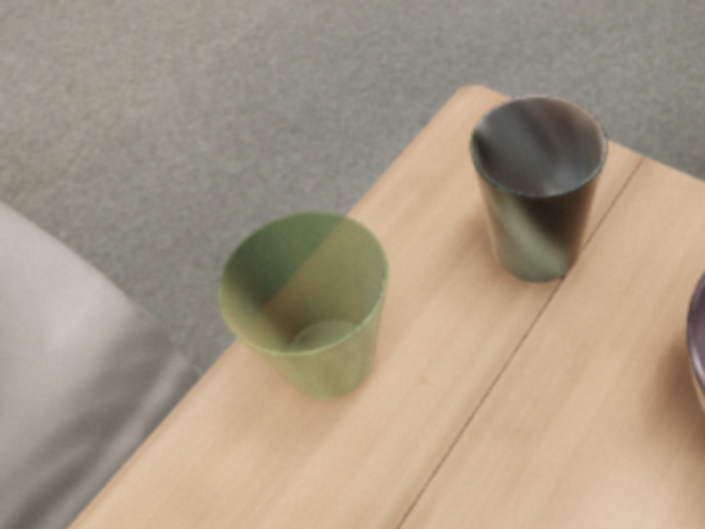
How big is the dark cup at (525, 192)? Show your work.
Real span ≈ 11.1 cm
Edges: (505, 271), (552, 95)
Span in pixels = √((552 − 505)² + (271 − 95)²) = 182 px
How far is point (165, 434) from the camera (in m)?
0.505
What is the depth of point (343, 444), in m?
0.496
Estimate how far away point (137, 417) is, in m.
0.835
